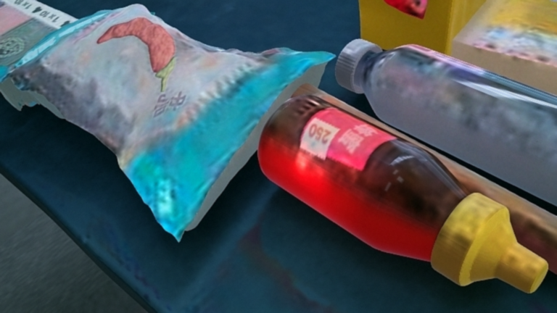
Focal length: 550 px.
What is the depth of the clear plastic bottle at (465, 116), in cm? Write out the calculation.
True span ≈ 5.1 cm
Endpoints: (448, 153), (488, 70)
Span in pixels = √((488 − 448)² + (153 − 70)²) = 92 px
Depth = focal length × true span ÷ span in pixels = 550 × 5.1 ÷ 92 = 30.5 cm
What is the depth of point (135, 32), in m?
0.399
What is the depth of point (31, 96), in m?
0.435
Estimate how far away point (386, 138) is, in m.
0.281
